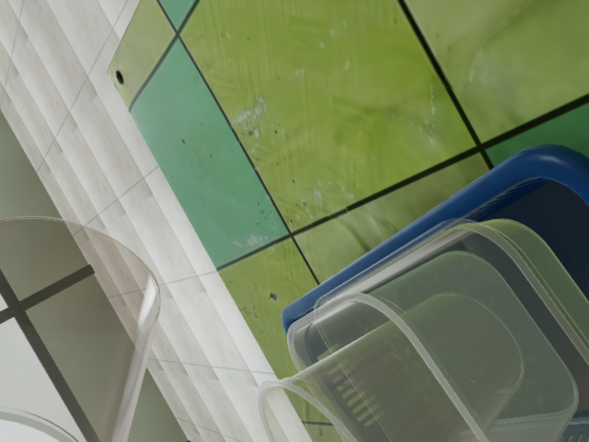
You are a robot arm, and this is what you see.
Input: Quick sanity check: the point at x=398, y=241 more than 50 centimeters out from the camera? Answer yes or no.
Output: no
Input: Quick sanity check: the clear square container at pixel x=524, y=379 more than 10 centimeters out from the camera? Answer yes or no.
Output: yes
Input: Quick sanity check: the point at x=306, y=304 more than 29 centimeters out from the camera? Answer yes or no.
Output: yes
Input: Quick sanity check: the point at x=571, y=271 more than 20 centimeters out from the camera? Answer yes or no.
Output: yes
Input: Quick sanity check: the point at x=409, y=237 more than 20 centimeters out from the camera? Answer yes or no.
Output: yes
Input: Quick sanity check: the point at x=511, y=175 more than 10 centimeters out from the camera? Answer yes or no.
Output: yes
